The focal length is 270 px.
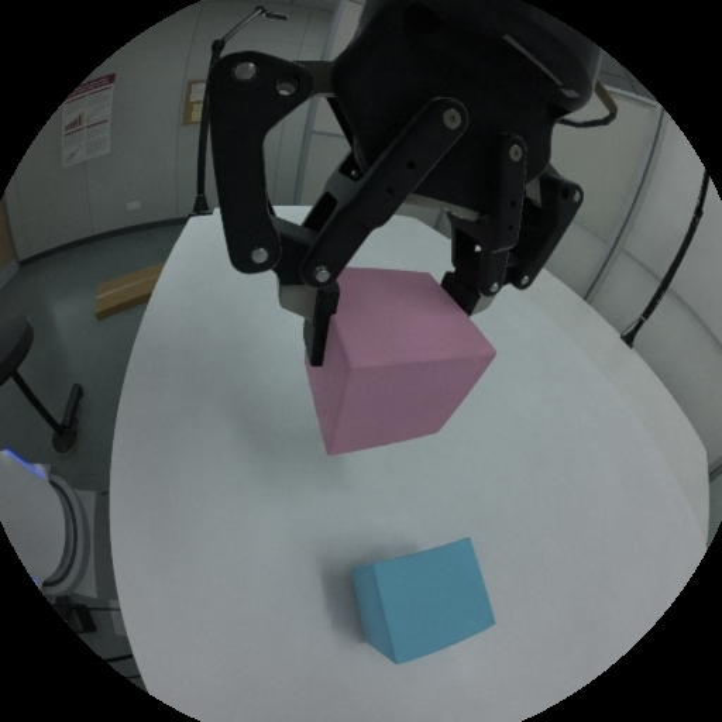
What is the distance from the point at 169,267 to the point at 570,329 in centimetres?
89.5

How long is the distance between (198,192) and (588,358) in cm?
106.4

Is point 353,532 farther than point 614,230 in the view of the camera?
No

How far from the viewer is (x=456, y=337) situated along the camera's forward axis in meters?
0.096

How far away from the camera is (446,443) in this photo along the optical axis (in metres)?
0.244

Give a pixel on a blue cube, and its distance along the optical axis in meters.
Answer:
(425, 600), 0.096 meters

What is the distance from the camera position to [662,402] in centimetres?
45.4

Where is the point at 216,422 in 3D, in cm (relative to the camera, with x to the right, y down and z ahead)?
(-12.5, 5.3, 20.8)

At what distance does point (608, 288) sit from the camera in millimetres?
773

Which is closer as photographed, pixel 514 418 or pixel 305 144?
pixel 514 418

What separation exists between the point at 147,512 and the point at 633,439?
68.5cm

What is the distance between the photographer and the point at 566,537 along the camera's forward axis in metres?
0.178

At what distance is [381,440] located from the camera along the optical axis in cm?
12.0

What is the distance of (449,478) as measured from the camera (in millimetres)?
217

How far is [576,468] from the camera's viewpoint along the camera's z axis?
24.4 centimetres

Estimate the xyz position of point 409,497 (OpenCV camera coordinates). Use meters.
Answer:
(0.039, 0.110, 0.199)

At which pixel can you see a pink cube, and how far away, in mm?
(396,384), 89 mm

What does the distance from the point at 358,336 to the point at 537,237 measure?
90 mm

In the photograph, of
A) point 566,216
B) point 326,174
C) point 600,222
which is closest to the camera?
point 566,216
